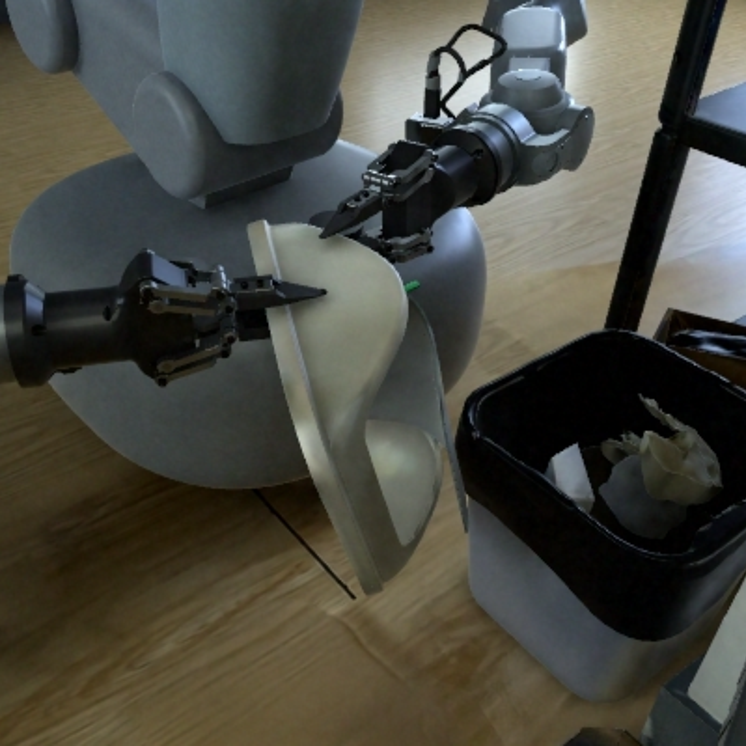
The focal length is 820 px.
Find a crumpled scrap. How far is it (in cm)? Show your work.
Pixel: (649, 508)
Opposite edges: (608, 503), (695, 429)
Apparent span = √((695 − 608)² + (503 − 429)²) = 114 px
Physical span ≈ 10.3 cm
Distance from the camera = focal length × physical span / apparent span = 820 × 10.3 / 114 = 74.1 cm
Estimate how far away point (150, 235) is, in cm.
92.8
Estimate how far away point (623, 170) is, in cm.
173.5
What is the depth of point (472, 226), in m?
1.00
